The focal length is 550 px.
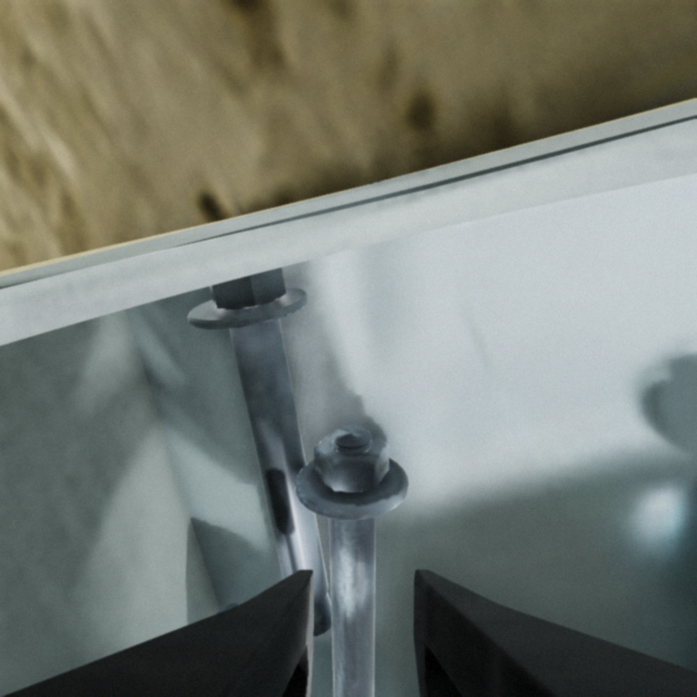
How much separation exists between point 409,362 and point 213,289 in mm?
40

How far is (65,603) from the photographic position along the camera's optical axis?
0.093 meters

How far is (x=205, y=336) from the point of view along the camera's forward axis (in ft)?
0.387

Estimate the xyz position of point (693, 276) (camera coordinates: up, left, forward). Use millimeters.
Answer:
(12, -60, 96)

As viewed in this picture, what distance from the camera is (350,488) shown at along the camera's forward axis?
10.4cm

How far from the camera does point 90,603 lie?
0.322ft

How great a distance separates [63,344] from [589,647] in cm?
9.4

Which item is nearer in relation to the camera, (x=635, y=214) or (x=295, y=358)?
(x=635, y=214)

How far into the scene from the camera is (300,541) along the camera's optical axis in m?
0.117

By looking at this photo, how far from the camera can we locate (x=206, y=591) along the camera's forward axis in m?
0.136

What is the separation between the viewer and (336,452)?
4.12 inches

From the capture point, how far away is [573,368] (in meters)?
0.105

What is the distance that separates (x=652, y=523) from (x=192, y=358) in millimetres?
100

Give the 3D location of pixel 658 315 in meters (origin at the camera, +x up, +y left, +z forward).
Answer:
(0.006, -0.055, 0.099)

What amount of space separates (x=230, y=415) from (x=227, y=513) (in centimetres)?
2.5

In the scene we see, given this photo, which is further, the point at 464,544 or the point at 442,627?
the point at 464,544

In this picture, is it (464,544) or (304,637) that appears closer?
(304,637)
